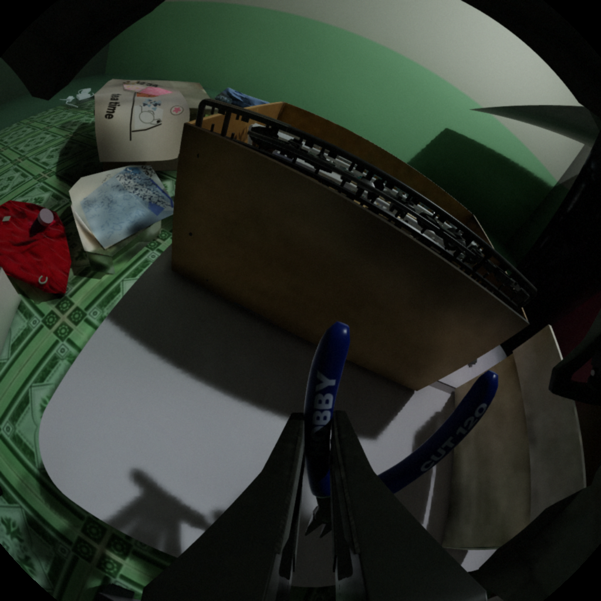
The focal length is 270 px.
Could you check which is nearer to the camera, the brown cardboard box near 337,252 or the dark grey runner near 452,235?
the dark grey runner
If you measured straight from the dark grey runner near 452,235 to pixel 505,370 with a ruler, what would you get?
about 21.0 centimeters
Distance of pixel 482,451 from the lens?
about 20.5 centimeters
